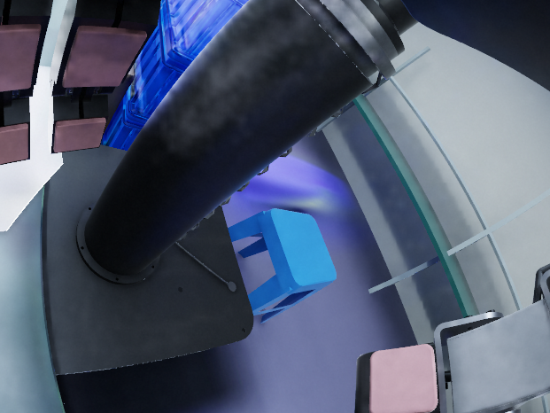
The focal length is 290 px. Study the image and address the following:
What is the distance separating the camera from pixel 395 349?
3.08 inches

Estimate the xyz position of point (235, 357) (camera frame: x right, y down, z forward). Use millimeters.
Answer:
(-165, 625, 1096)

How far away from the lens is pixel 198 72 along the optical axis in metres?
0.28

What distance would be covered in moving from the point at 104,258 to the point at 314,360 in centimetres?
130.7

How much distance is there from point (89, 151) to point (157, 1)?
691 mm

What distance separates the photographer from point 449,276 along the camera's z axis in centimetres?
164.6

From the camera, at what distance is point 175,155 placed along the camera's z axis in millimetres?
325

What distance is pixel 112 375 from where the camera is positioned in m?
0.71

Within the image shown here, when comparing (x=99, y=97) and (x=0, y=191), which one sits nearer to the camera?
(x=99, y=97)

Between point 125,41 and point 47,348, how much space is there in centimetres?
20.8

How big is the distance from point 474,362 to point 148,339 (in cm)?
59.0

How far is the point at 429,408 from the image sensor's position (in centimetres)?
6.0

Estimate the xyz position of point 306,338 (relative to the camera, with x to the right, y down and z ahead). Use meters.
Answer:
(0.173, 0.715, 1.477)

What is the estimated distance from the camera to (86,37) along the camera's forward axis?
6.4cm

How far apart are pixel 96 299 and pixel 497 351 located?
0.60 m

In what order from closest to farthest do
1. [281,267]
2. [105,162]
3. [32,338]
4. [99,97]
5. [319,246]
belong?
[99,97]
[32,338]
[105,162]
[281,267]
[319,246]

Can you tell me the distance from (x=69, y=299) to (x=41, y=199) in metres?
0.34

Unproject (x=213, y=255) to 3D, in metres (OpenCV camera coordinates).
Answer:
(-0.164, 0.132, 0.768)

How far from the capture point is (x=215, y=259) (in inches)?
30.16

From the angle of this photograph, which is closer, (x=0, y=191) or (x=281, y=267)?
(x=0, y=191)

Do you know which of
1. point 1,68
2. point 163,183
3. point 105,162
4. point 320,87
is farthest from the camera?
point 105,162

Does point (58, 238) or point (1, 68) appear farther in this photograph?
point (58, 238)

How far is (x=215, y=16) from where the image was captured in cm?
56.3
